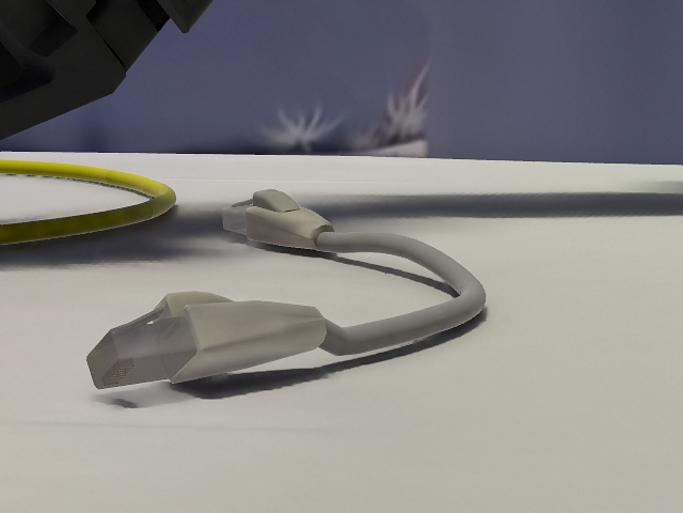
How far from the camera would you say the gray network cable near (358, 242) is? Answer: Around 42.5 cm.
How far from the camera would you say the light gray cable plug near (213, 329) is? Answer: Around 27.7 cm.
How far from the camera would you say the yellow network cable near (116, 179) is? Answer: Around 61.0 cm.
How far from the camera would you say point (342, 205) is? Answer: Around 56.4 cm.
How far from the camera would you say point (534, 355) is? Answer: Around 31.6 cm.
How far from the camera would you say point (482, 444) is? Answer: Around 25.0 cm.
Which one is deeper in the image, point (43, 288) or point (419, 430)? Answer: Point (43, 288).
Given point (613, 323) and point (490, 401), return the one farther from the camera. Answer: Point (613, 323).
